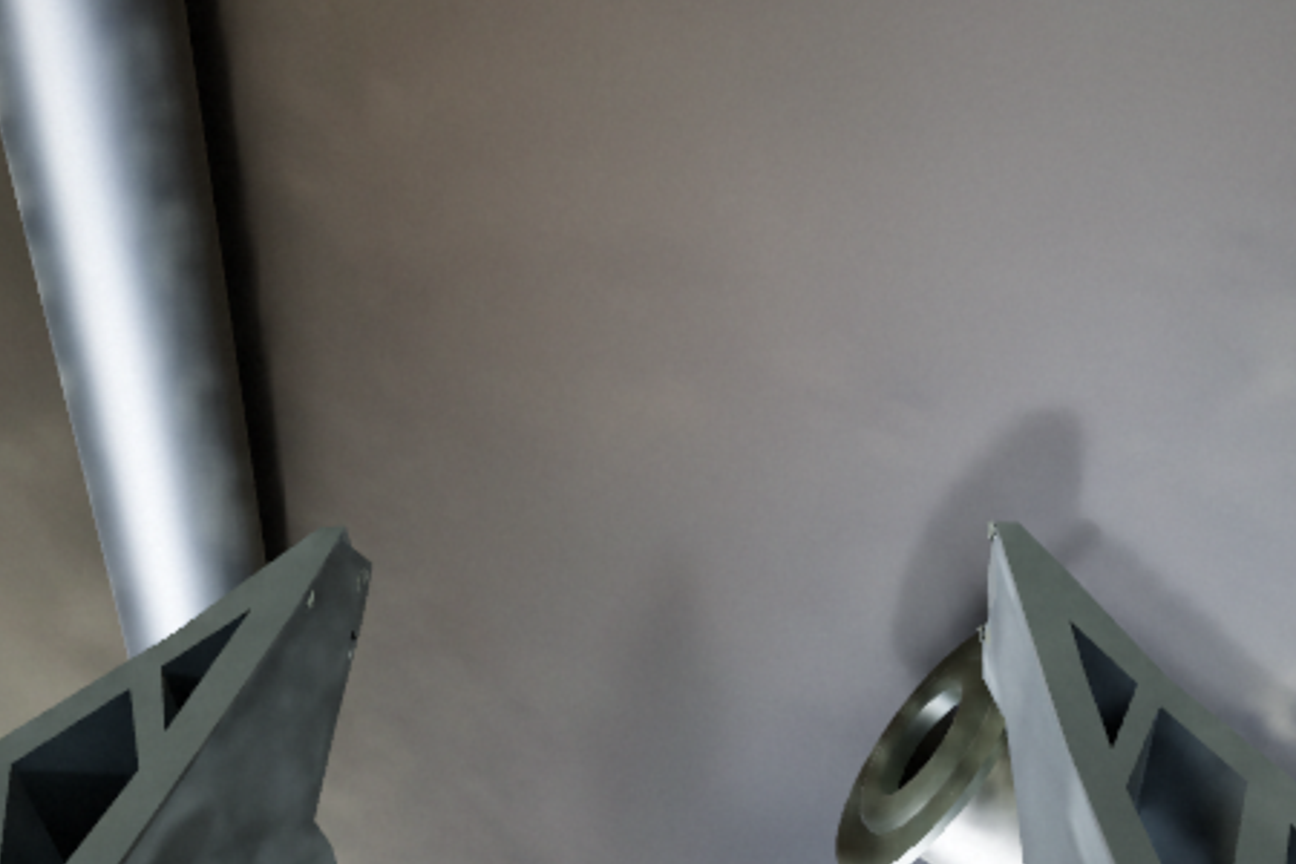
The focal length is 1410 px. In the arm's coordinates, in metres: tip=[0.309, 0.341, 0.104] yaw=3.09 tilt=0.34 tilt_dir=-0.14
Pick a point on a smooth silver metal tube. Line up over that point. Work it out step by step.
Smooth silver metal tube: at (67, 36)
Spot straight below the gripper: (979, 155)
Error right in the picture ≈ -0.096 m
Error up in the picture ≈ 0.008 m
Picture right, in the arm's axes = (cos(yaw), sin(yaw)) = (cos(3.09), sin(3.09)) = (-0.999, 0.052)
Picture up, in the arm's axes = (-sin(yaw), cos(yaw)) = (-0.052, -0.999)
Move = error right * picture right + error up * picture up = -0.096 * (-0.999, 0.052) + 0.008 * (-0.052, -0.999) = (0.095, -0.013) m
Goal = tip + move = (0.309, 0.341) + (0.095, -0.013) = (0.404, 0.328) m
Length of the move = sqrt(0.095^2 + (-0.013)^2) = 0.096 m
Lined up before moving (within 0.02 m)? 0.096 >= 0.02, so no
